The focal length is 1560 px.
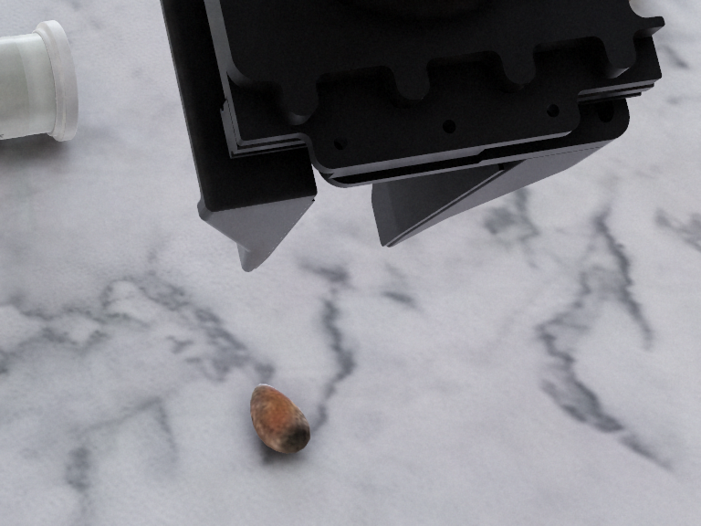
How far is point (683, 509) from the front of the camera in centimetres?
38.8

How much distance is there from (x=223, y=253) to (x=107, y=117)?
6.8 centimetres

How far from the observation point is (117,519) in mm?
357

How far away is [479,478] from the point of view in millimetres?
385

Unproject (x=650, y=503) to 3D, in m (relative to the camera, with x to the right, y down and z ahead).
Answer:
(0.075, 0.060, 0.388)

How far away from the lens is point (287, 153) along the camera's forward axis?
28.1cm

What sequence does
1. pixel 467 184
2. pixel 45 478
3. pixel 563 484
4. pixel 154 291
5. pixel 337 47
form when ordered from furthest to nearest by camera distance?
pixel 154 291
pixel 563 484
pixel 45 478
pixel 467 184
pixel 337 47

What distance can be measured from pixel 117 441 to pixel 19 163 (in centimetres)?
11.0

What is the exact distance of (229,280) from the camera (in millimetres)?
425

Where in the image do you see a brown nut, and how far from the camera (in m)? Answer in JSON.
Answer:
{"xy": [290, 431], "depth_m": 0.376}

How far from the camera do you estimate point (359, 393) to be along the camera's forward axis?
0.40m

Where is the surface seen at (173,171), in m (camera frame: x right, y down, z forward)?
(-0.052, -0.027, 0.457)

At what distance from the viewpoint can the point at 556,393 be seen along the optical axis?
412mm

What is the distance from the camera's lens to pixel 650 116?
1.706 feet

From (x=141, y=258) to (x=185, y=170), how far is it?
0.04m

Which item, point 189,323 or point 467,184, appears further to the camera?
point 189,323

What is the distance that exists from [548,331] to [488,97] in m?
0.17

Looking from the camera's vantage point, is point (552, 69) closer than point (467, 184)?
Yes
